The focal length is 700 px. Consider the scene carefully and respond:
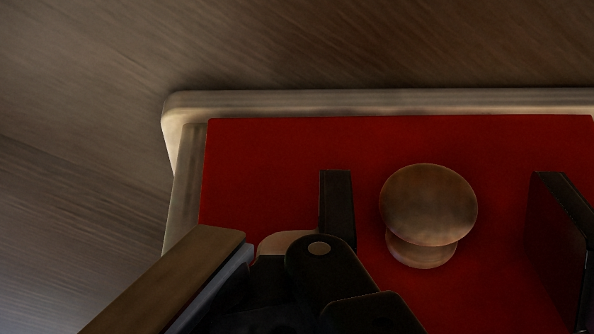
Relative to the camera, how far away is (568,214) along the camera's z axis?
141mm

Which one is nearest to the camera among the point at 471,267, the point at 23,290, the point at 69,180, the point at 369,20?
the point at 471,267

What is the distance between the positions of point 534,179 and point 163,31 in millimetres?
108

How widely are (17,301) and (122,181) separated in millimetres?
110

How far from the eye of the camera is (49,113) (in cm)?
22.4

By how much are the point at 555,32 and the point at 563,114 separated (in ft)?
0.09

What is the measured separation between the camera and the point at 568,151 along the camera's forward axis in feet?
0.65

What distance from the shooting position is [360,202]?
18.6 centimetres

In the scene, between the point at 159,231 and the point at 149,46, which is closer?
the point at 149,46

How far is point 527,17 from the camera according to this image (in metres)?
0.19

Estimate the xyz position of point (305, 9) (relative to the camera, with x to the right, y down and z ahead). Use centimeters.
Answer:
(0.2, -4.3, 19.1)

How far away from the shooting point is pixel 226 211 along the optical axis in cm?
18.5

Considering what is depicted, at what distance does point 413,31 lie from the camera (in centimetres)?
19.6

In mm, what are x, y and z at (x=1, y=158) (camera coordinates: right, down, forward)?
(-101, -3, 242)

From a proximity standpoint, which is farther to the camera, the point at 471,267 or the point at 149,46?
the point at 149,46

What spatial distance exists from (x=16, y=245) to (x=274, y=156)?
0.464ft

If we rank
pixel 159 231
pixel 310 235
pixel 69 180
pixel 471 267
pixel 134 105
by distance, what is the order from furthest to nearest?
pixel 159 231
pixel 69 180
pixel 134 105
pixel 471 267
pixel 310 235

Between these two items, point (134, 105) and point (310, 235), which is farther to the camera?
point (134, 105)

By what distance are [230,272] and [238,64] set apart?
10.4 cm

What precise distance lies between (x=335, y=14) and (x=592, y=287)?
0.327ft

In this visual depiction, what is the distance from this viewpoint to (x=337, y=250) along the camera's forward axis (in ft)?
0.40

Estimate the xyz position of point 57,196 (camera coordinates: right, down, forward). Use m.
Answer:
(-0.088, 0.011, 0.258)

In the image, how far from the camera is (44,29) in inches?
7.79
